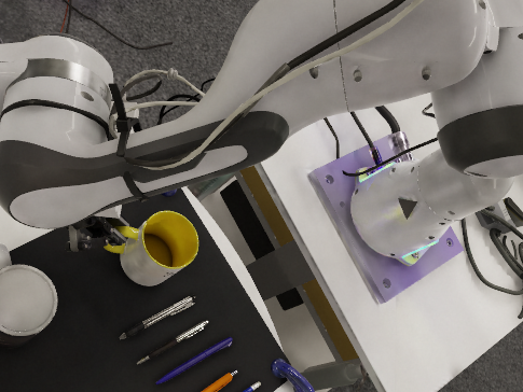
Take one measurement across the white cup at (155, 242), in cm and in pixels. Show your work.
Physical size ≈ 11.9 cm
Opposite edges: (121, 265), (189, 220)
Apparent size = √((189 - 121)² + (265 - 220)²) = 82 px
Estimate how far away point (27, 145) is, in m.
0.539
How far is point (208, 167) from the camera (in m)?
0.543
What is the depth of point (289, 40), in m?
0.501
